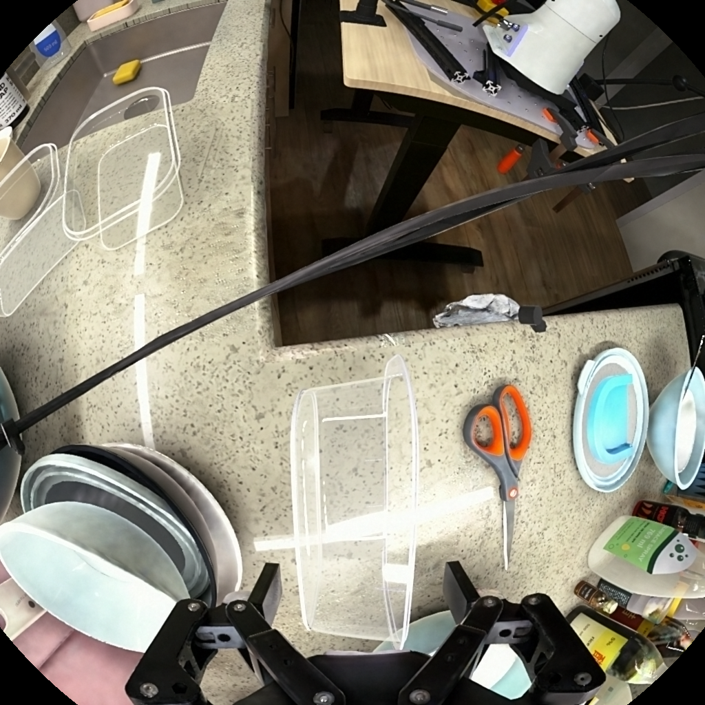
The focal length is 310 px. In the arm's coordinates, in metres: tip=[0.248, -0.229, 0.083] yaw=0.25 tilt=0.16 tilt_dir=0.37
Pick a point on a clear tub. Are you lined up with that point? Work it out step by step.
Clear tub: pixel (102, 193)
Going straight down, the gripper lands at: (340, 508)
Offset right in the picture ≈ -0.276 m
Offset up in the picture ≈ 0.307 m
Picture right, in the arm's axes = (cos(yaw), sin(yaw)) = (cos(0.25), sin(0.25)) = (0.969, 0.247)
Picture up, in the arm's axes = (-sin(yaw), cos(yaw)) = (-0.247, 0.969)
Move = offset right × picture right + offset up × picture up = -0.276 × (0.969, 0.247) + 0.307 × (-0.247, 0.969) = (-0.343, 0.229) m
Target = tip + move = (0.248, -0.229) + (-0.343, 0.229) = (-0.095, 0.000) m
Length of the move = √((-0.343)² + 0.229²) = 0.412 m
Lined up (within 0.02 m)? 0.412 ≥ 0.02, so no
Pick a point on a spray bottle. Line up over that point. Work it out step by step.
Spray bottle: pixel (629, 560)
Going straight down, the gripper lands at: (340, 508)
Offset right in the picture ≈ 0.345 m
Offset up in the picture ≈ -0.127 m
Picture right, in the arm's axes = (cos(yaw), sin(yaw)) = (cos(0.25), sin(0.25)) = (0.969, 0.247)
Picture up, in the arm's axes = (-sin(yaw), cos(yaw)) = (-0.247, 0.969)
Move = offset right × picture right + offset up × picture up = 0.345 × (0.969, 0.247) + (-0.127) × (-0.247, 0.969) = (0.366, -0.038) m
Target = tip + move = (0.248, -0.229) + (0.366, -0.038) = (0.614, -0.267) m
Length of the move = √(0.366² + (-0.038)²) = 0.368 m
Already lined up (within 0.02 m)? 0.368 ≥ 0.02, so no
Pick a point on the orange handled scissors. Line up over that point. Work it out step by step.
Orange handled scissors: pixel (505, 463)
Going straight down, the gripper lands at: (340, 508)
Offset right in the picture ≈ 0.154 m
Offset up in the picture ≈ 0.029 m
Picture right, in the arm's axes = (cos(yaw), sin(yaw)) = (cos(0.25), sin(0.25)) = (0.969, 0.247)
Picture up, in the arm's axes = (-sin(yaw), cos(yaw)) = (-0.247, 0.969)
Move = offset right × picture right + offset up × picture up = 0.154 × (0.969, 0.247) + 0.029 × (-0.247, 0.969) = (0.142, 0.066) m
Target = tip + move = (0.248, -0.229) + (0.142, 0.066) = (0.390, -0.163) m
Length of the move = √(0.142² + 0.066²) = 0.157 m
Already lined up (within 0.02 m)? 0.157 ≥ 0.02, so no
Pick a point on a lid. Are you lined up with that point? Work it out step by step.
Lid: pixel (637, 413)
Going straight down, the gripper lands at: (340, 508)
Offset right in the picture ≈ 0.434 m
Offset up in the picture ≈ 0.052 m
Picture right, in the arm's axes = (cos(yaw), sin(yaw)) = (cos(0.25), sin(0.25)) = (0.969, 0.247)
Picture up, in the arm's axes = (-sin(yaw), cos(yaw)) = (-0.247, 0.969)
Move = offset right × picture right + offset up × picture up = 0.434 × (0.969, 0.247) + 0.052 × (-0.247, 0.969) = (0.408, 0.158) m
Target = tip + move = (0.248, -0.229) + (0.408, 0.158) = (0.656, -0.071) m
Length of the move = √(0.408² + 0.158²) = 0.438 m
Lined up (within 0.02 m)? 0.438 ≥ 0.02, so no
